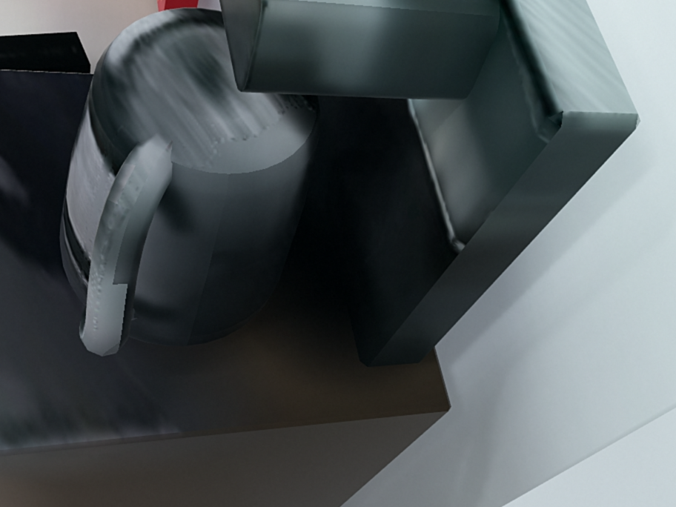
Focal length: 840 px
what depth is the dark kettle at (176, 133) at
42.4 centimeters
What's the depth to the spot at pixel (503, 262)?
48.0 centimeters
How much farther than the spot at pixel (456, 19) is the spot at pixel (408, 133) from the camera?
10.6 centimeters
Measure the straight-line distance from the dark kettle at (176, 133) to the spot at pixel (145, 80).
3.5 centimeters
Tell me how far into the scene the spot at pixel (145, 80) sits, measured from the camera.
43.3 centimeters
In this picture, how far from the camera is the spot at pixel (138, 24)?
45.7 centimeters
How far off is the spot at pixel (449, 265) from whoever took this picture?
46.9 centimeters
Distance of the spot at pixel (227, 118) from the lens?
43.4 centimeters
